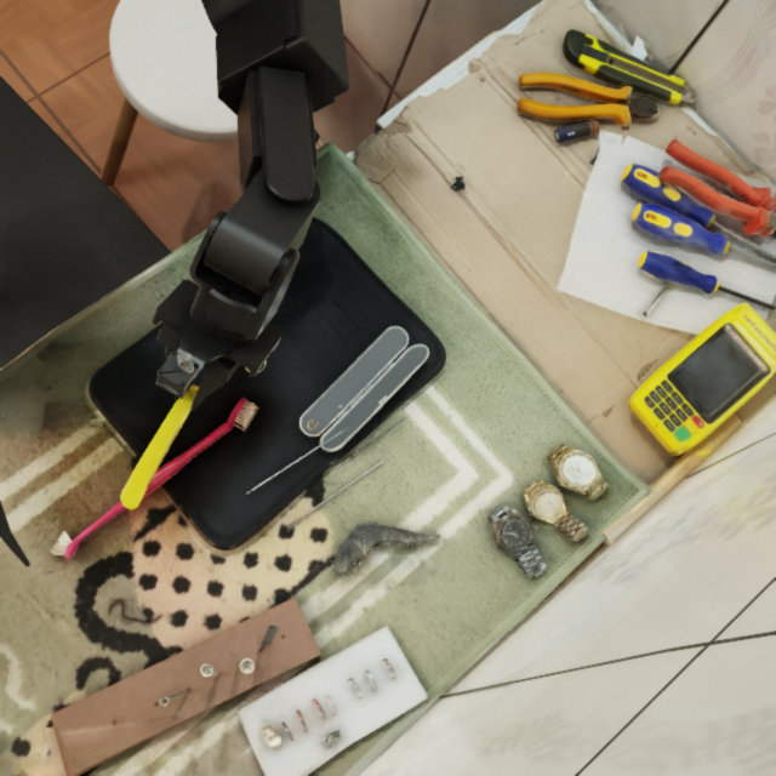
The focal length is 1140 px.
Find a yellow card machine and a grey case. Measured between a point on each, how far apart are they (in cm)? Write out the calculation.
Yellow card machine: pixel (690, 391), depth ≈ 116.5 cm
Grey case: pixel (355, 384), depth ≈ 114.8 cm
Difference across the image ≈ 34.1 cm
Depth difference = 116.5 - 114.8 = 1.7 cm
Straight-line distance = √(difference across the image² + depth difference²) = √(34.1² + 1.7²) = 34.1 cm
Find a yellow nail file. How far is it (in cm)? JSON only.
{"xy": [138, 480], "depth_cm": 103.1}
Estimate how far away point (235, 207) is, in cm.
94.1
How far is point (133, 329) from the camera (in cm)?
113.7
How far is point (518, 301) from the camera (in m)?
1.209
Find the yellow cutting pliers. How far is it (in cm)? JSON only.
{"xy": [628, 112], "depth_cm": 126.8}
